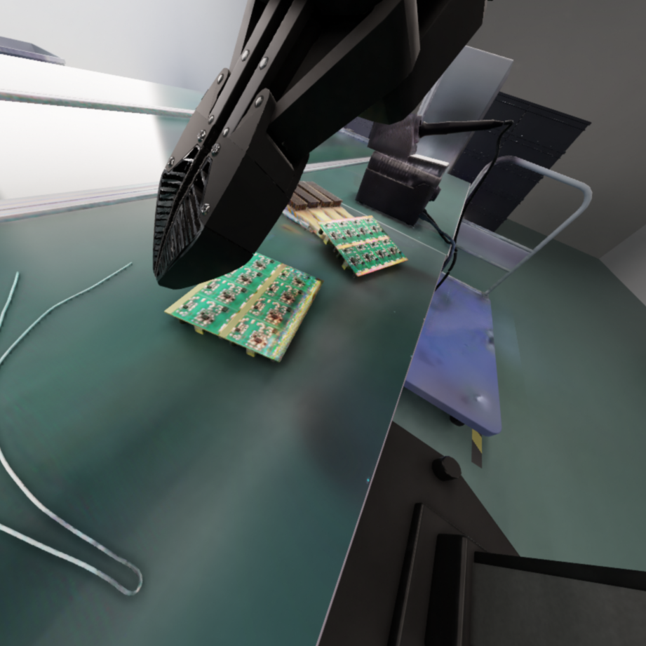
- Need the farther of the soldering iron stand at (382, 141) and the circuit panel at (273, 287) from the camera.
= soldering iron stand
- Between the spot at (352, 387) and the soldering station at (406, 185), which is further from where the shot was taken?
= soldering station at (406, 185)
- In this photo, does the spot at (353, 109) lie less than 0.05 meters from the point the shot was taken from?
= No.
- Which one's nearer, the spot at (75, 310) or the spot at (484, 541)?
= spot at (75, 310)
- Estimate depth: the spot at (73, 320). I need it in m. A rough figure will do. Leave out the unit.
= 0.15
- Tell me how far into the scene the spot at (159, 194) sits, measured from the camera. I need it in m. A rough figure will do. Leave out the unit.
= 0.11
